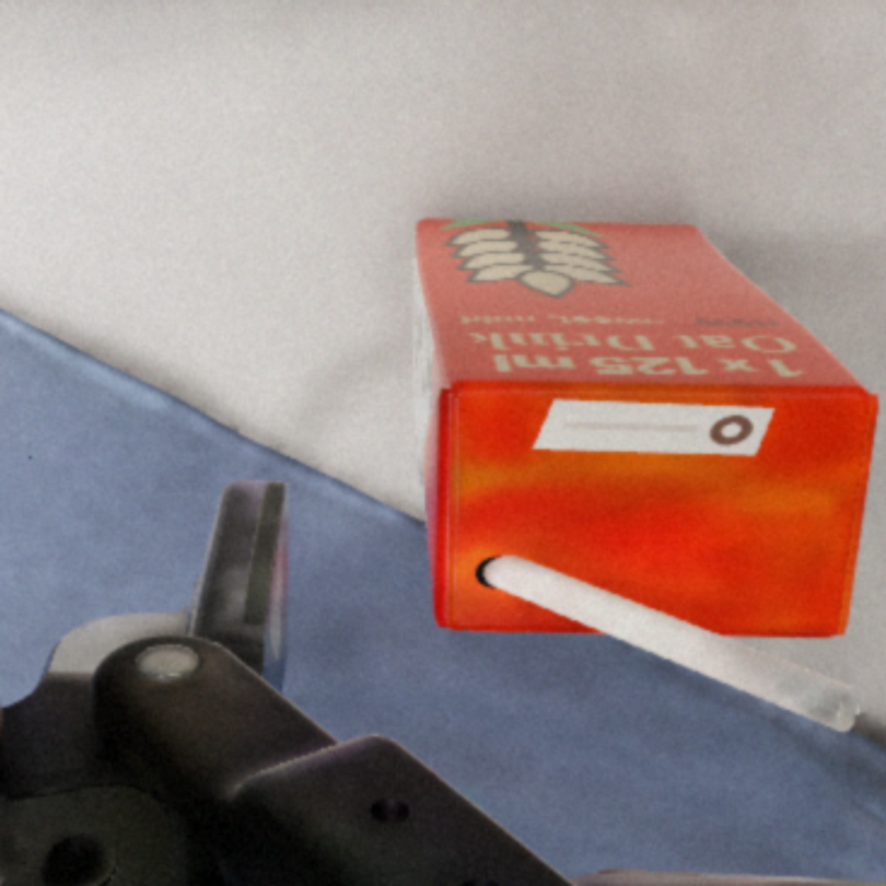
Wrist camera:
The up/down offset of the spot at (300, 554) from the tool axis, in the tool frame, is 4.4 cm down.
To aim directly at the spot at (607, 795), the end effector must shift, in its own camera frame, down.
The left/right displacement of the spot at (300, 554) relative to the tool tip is 4.3 cm to the left.
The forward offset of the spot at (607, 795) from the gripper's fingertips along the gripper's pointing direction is 8.4 cm.
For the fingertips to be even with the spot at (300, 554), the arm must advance 8.4 cm.
